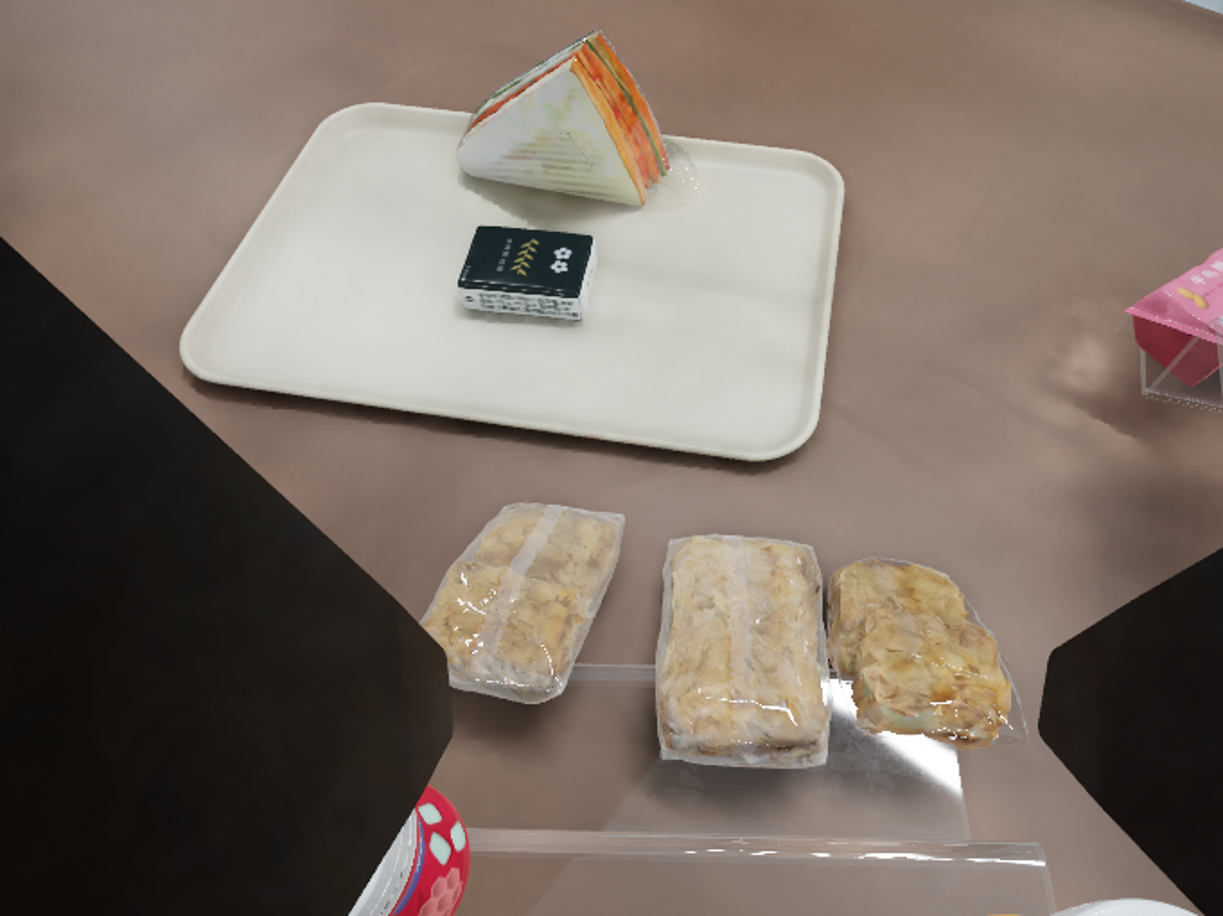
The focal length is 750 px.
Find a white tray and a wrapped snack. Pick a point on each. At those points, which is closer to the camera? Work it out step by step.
White tray: at (340, 250), depth: about 49.4 cm
Wrapped snack: at (735, 611), depth: about 32.8 cm
Depths: 32.8 < 49.4
Closer to the camera: wrapped snack
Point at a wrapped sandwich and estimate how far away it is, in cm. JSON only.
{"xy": [548, 117], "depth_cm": 45.9}
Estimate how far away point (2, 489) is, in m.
0.03
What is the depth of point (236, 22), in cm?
63.1
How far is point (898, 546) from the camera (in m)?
0.39
